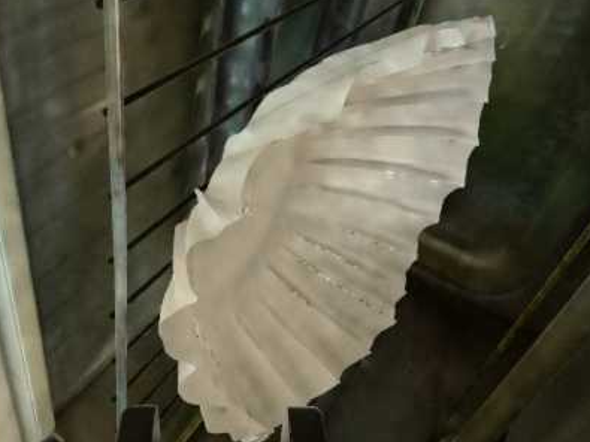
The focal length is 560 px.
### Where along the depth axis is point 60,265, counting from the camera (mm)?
187 mm.

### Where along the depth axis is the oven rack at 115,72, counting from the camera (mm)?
96 mm.

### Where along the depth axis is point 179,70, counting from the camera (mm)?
120 mm.

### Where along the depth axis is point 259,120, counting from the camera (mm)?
140 mm.

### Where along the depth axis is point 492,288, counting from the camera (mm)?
330 mm.

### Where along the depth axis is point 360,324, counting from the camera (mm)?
244 mm.

